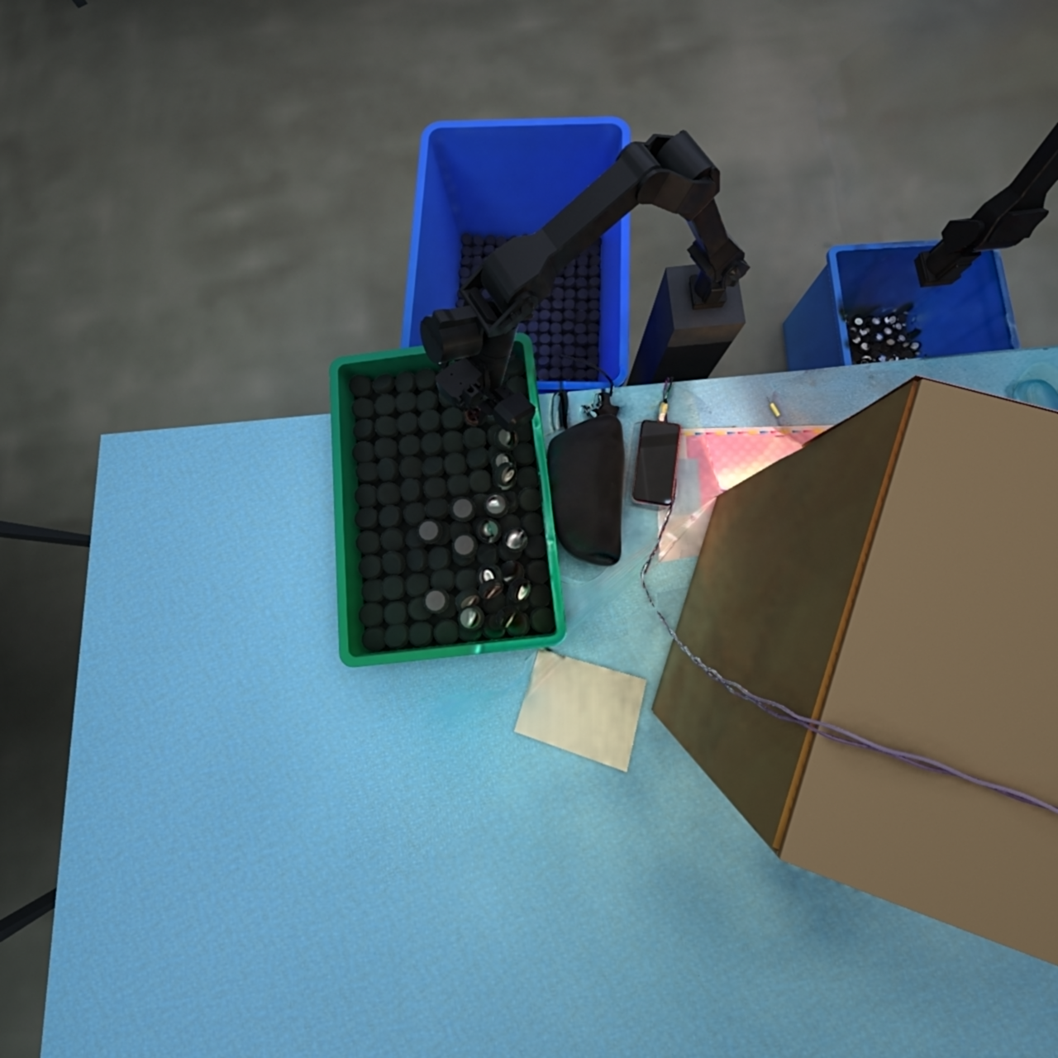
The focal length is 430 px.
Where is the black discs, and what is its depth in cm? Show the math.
Position in the image: (380, 528)
Edge pixels: (356, 544), (450, 532)
Size in pixels = √((450 − 356)² + (544 − 532)²) = 95 px
Physical size ≈ 17.2 cm
Distance from the camera = focal length × physical size ÷ size in pixels = 430 × 17.2 ÷ 95 = 77.9 cm
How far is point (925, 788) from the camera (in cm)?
33.0
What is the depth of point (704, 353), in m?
0.961
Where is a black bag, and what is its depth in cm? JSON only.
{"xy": [576, 489], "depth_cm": 74.0}
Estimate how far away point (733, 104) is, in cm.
171.0
